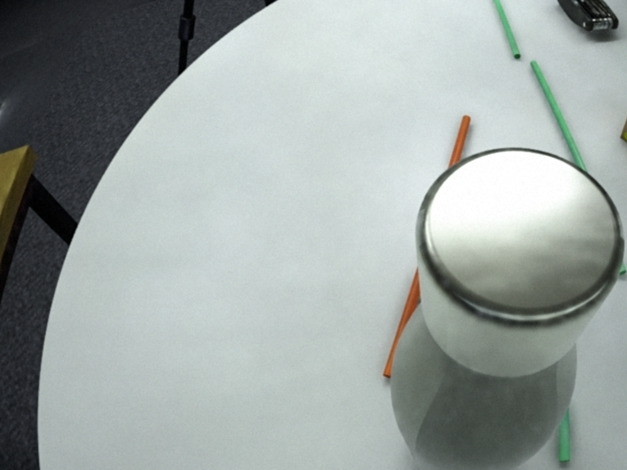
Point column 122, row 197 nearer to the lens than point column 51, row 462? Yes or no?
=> No.
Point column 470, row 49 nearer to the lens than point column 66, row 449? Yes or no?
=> No.
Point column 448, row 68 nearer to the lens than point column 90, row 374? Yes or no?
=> No.
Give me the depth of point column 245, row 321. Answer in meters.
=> 0.36
